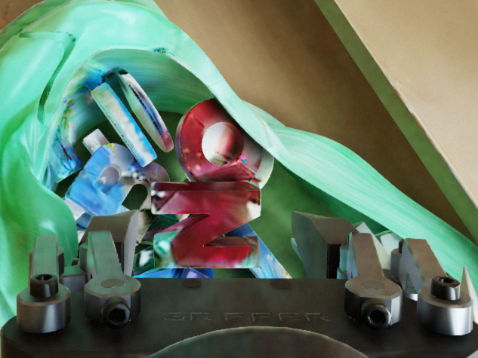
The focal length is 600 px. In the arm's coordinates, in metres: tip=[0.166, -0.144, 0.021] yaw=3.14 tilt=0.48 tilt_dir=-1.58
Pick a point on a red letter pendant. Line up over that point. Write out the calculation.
Red letter pendant: pixel (203, 231)
Where the gripper would land: (209, 235)
Gap right in the picture ≈ -0.003 m
Gap up in the picture ≈ 0.001 m
Picture right, in the arm's axes = (cos(yaw), sin(yaw)) = (cos(3.14), sin(3.14)) = (-1.000, 0.002)
Picture up, in the arm's axes = (-sin(yaw), cos(yaw)) = (-0.002, -1.000)
Move = gap right × picture right + gap up × picture up = -0.003 × (-1.000, 0.002) + 0.001 × (-0.002, -1.000) = (0.003, -0.001) m
New position = tip + move = (0.166, -0.144) + (0.003, -0.001) = (0.169, -0.145) m
Length of the move = √(0.003² + (-0.001)²) = 0.003 m
Lined up already (within 0.02 m)? 0.003 < 0.02, so yes
